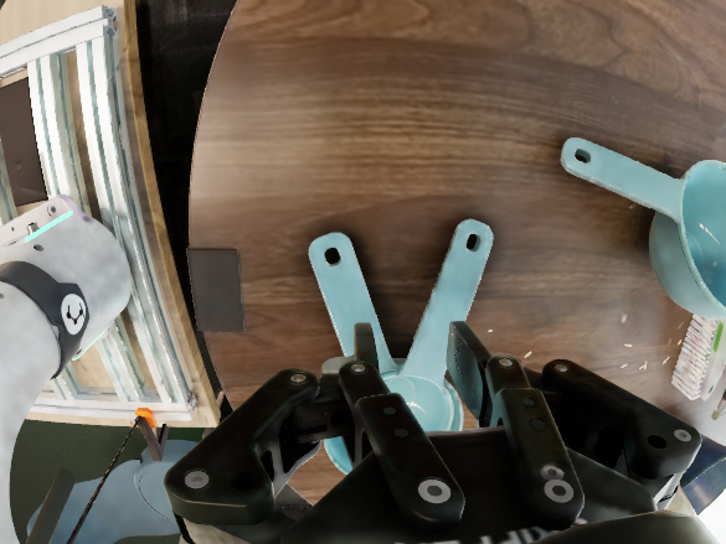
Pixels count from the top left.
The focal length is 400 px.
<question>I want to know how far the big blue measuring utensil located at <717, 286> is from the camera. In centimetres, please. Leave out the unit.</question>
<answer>19.3</answer>
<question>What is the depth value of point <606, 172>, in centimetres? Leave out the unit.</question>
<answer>17.2</answer>
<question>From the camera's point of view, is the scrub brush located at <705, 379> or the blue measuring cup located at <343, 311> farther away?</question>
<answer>scrub brush</answer>
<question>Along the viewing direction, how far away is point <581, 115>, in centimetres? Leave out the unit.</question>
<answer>18.2</answer>
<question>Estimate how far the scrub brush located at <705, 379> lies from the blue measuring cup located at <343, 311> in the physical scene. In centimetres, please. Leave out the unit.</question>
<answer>30.7</answer>
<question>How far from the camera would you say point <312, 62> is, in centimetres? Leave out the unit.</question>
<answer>16.4</answer>
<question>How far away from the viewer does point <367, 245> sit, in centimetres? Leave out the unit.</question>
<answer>20.5</answer>
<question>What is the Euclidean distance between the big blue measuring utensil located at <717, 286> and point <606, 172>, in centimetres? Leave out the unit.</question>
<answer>12.9</answer>
